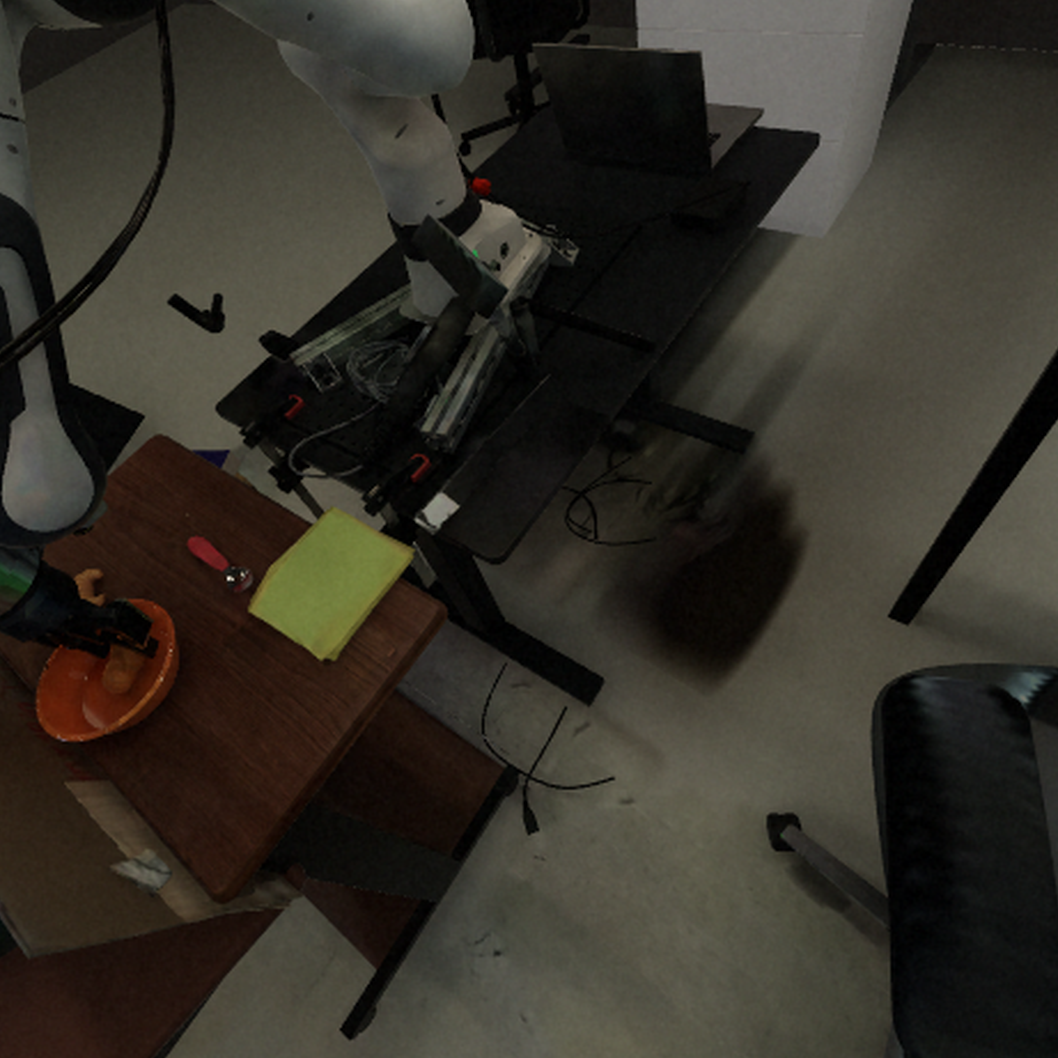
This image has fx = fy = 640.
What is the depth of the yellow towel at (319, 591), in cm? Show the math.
Real size ≈ 15.8 cm
Opposite edges: (286, 635), (369, 526)
Apparent size = sqrt((369 - 286)^2 + (635 - 526)^2) = 137 px
Distance = focal length * real size / apparent size = 640 * 15.8 / 137 = 73.8 cm
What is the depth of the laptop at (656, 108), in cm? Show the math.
Real size ≈ 39.5 cm
Opposite edges: (548, 100), (760, 117)
Apparent size = sqrt((760 - 548)^2 + (117 - 100)^2) = 213 px
Distance = focal length * real size / apparent size = 640 * 39.5 / 213 = 118.7 cm
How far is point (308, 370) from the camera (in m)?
0.986
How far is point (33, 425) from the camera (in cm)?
47.1
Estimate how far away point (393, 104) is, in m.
0.772
